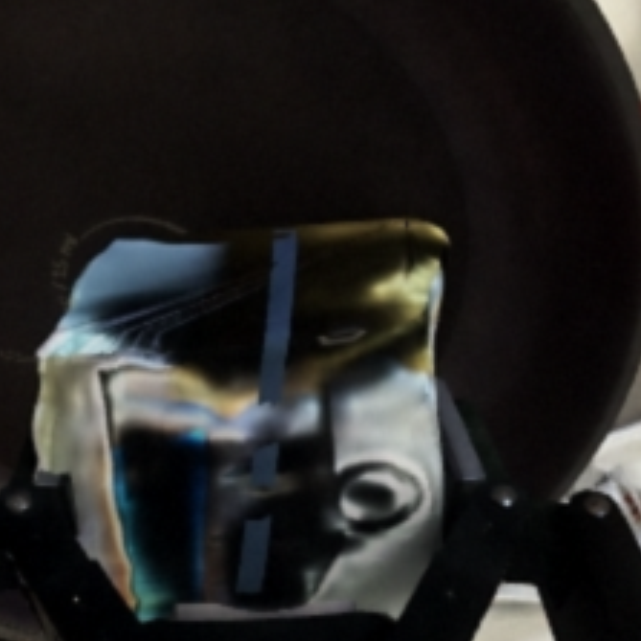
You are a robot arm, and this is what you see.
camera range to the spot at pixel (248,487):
13.1 cm
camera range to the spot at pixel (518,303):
22.8 cm
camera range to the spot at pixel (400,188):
20.8 cm
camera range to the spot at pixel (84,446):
12.6 cm
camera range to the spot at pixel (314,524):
13.6 cm
